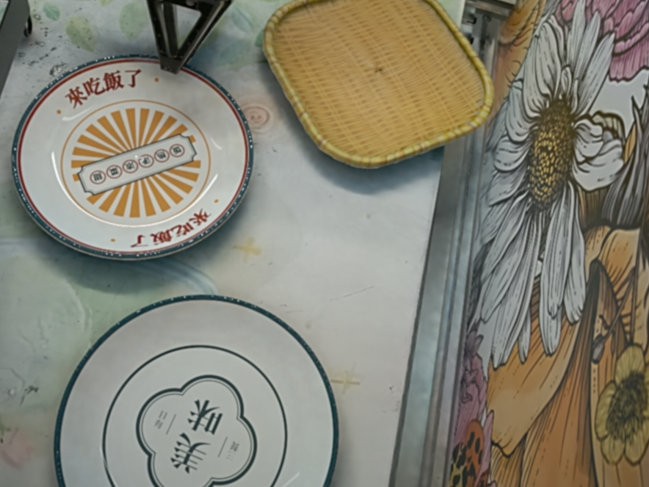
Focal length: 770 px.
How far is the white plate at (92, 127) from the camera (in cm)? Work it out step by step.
Real size ~ 19.9 cm
Edge pixels: (11, 157), (253, 157)
Apparent size = 253 - 11 = 242 px
Distance = focal length * real size / apparent size = 770 * 19.9 / 242 = 63.3 cm
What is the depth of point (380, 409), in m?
0.600
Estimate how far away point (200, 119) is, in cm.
69.5
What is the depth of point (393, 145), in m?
0.705
